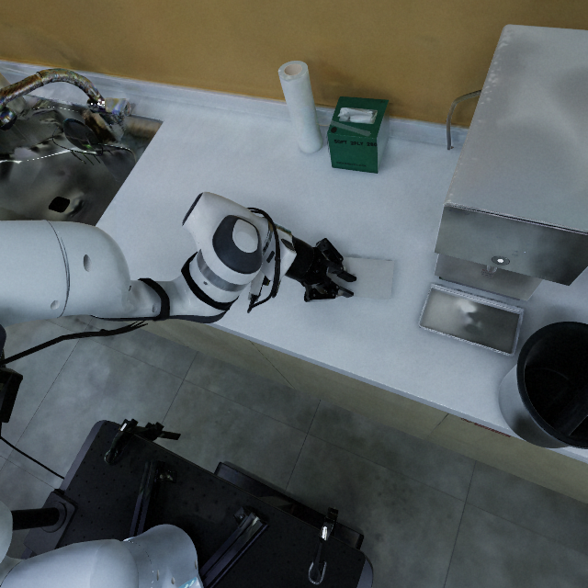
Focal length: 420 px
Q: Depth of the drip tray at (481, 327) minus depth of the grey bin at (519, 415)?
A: About 146 mm
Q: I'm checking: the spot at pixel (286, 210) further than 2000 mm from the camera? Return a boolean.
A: False
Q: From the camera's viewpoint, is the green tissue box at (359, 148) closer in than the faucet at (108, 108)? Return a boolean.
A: True
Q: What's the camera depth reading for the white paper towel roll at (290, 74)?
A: About 918 mm
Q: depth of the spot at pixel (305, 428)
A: About 1624 mm
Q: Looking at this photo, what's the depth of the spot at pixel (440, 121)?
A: About 959 mm
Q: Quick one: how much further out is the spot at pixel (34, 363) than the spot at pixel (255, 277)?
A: About 1190 mm
